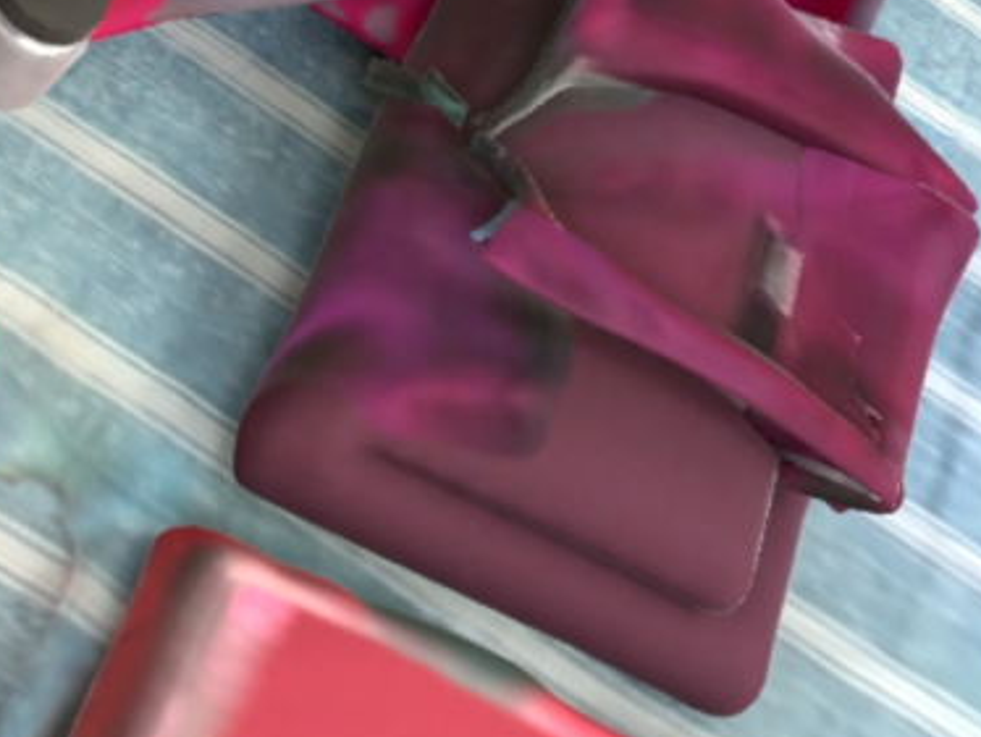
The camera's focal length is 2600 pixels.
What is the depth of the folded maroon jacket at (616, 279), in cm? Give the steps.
Physical size ≈ 21.5 cm
Opposite edges: (359, 154), (915, 424)
Size in pixels = √((915 - 359)² + (424 - 154)²) = 618 px
Distance = focal length × physical size / size in pixels = 2600 × 21.5 / 618 = 90.5 cm
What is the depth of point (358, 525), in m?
0.852
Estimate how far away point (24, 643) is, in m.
0.795
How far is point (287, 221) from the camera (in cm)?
93.6
